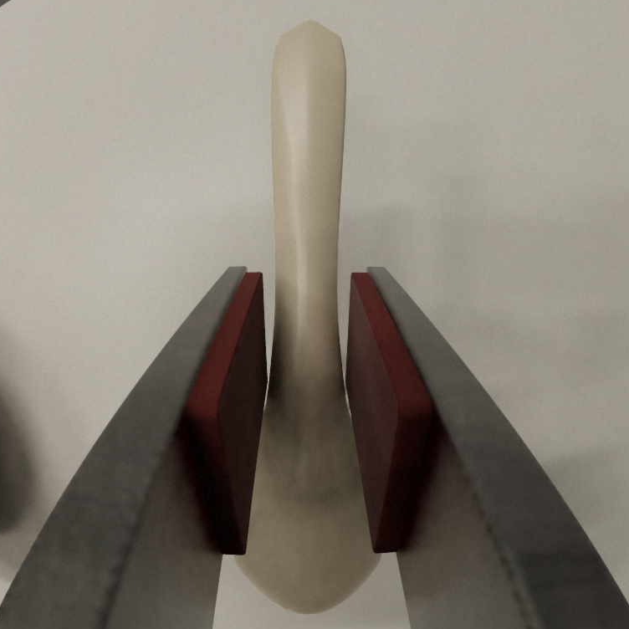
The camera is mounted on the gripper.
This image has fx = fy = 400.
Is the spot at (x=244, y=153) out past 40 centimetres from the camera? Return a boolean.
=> false
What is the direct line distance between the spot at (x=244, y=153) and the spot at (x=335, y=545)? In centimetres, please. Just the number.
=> 14.0
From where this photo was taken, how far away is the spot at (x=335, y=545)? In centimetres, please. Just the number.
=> 7.2
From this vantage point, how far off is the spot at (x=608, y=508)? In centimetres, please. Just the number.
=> 14.9
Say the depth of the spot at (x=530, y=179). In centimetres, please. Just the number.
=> 14.6
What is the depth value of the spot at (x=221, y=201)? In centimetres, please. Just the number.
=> 14.9
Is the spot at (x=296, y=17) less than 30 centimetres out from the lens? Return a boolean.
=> true
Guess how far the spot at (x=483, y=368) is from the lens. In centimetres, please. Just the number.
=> 14.9
